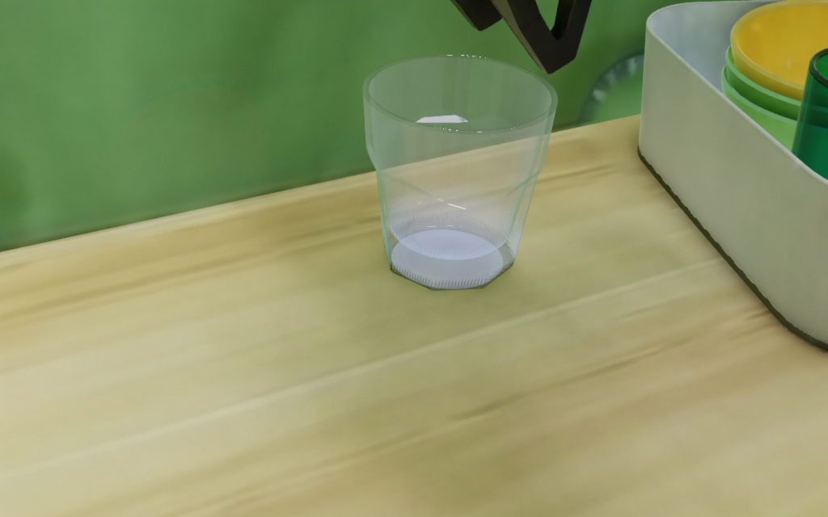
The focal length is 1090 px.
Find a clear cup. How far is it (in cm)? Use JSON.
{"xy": [470, 177], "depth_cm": 45.6}
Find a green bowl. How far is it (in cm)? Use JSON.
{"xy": [755, 97], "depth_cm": 55.9}
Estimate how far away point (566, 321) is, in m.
0.485
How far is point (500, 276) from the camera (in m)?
0.514
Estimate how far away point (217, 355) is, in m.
0.452
